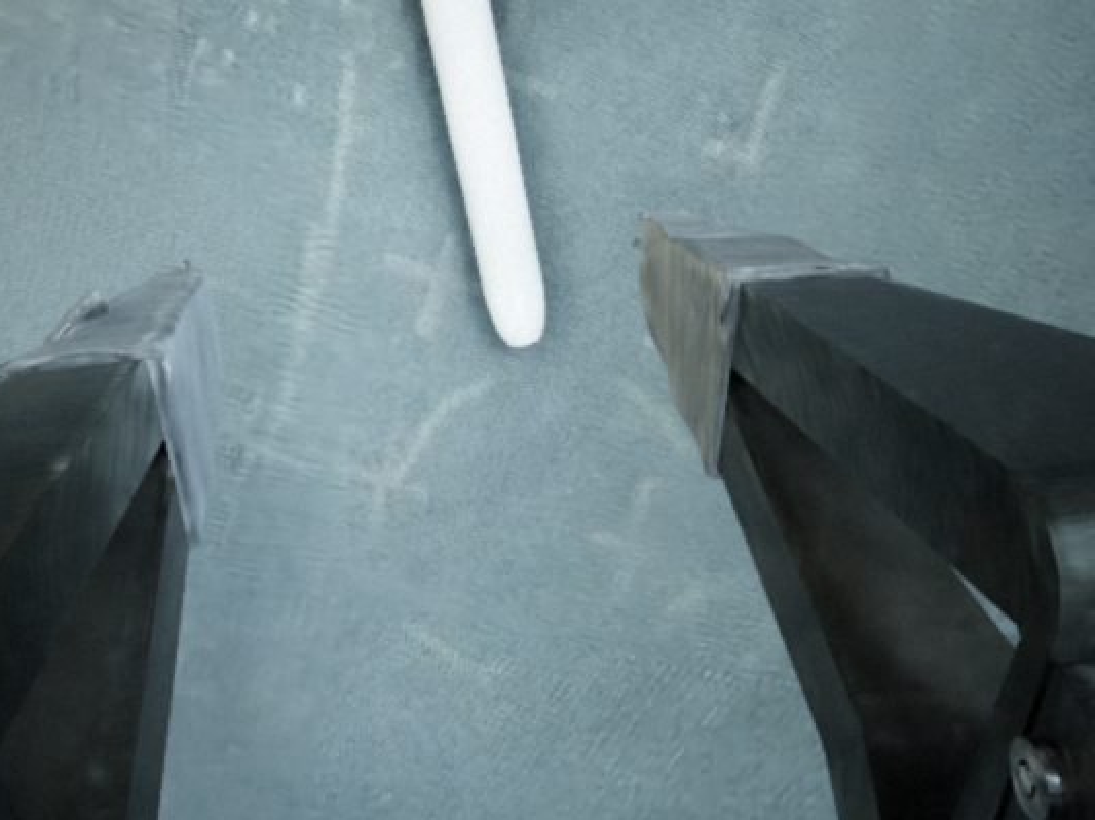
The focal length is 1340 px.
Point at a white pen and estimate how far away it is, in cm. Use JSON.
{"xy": [471, 50], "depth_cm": 23.5}
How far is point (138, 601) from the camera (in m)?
0.119
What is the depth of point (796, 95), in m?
0.262
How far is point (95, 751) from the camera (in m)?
0.111
